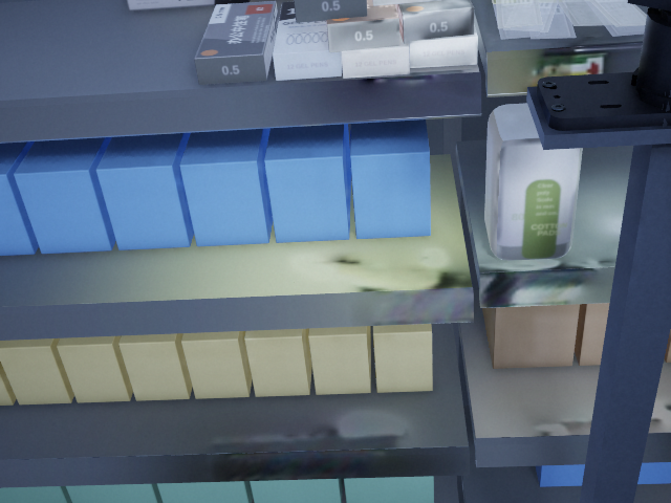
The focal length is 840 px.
Work out how far the grey pen box located at (246, 47) is from the camera's viewpoint.

Approximately 800 millimeters

What is the depth value of the white pen box located at (371, 60)?

Approximately 781 millimeters

checking depth order, the white container located at (537, 226) or pixel (526, 334) nearer the camera?

The white container located at (537, 226)

Is the camera closer to pixel (222, 497) than to the flat plastic packet located at (588, 12)? (Y/N)

N

Taking depth into account, what's the distance between the white pen box located at (371, 60) and the flat plastic packet located at (588, 12)?

Approximately 220 millimeters

What's the distance from my viewpoint to pixel (312, 222)?

Approximately 1004 millimeters

